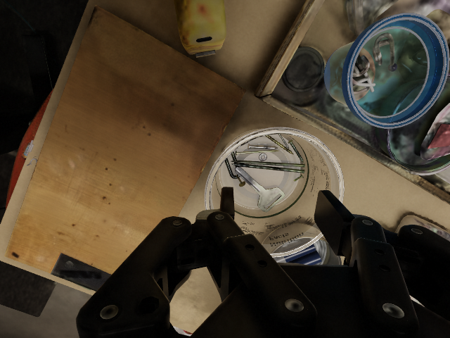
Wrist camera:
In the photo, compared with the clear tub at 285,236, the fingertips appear higher.
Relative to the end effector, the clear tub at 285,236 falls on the right.
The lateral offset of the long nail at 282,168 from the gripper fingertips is 0.03 metres to the right.
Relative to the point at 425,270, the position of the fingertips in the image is higher.
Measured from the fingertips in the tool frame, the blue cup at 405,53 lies 0.11 metres to the right, 0.09 metres up and 0.08 metres forward.
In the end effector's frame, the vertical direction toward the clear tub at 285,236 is down.
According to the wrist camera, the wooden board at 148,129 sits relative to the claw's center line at 0.03 metres up.
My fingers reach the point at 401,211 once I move 0.17 metres to the right, 0.07 metres down and 0.12 metres forward.
